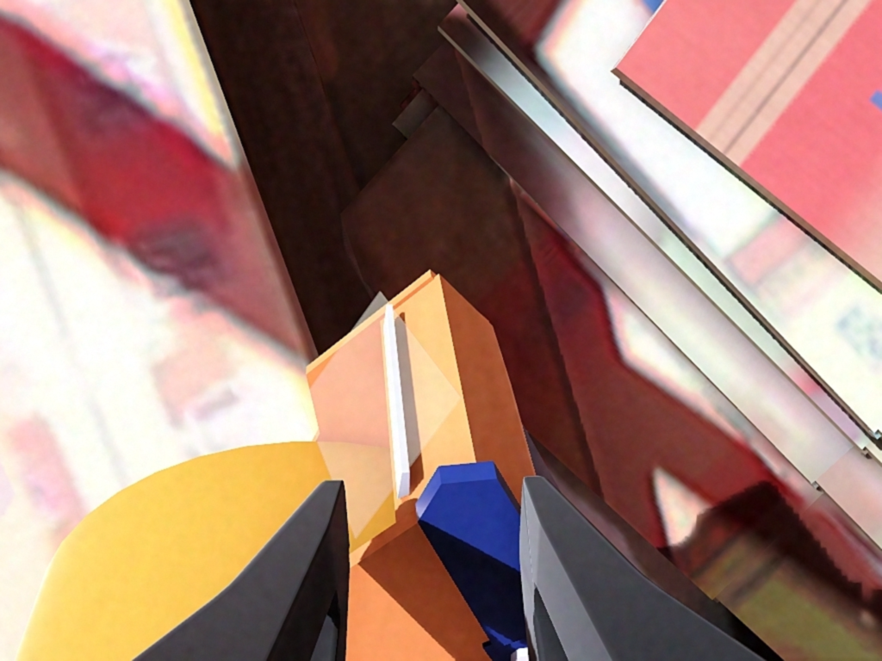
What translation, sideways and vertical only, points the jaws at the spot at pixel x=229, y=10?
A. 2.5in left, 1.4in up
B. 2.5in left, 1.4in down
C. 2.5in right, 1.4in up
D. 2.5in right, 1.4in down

A

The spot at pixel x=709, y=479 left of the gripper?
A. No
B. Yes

A

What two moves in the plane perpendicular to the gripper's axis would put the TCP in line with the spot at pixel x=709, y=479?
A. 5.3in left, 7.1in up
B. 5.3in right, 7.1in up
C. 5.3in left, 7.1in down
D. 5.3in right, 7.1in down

D

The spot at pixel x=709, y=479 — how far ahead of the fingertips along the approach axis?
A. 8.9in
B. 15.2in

A

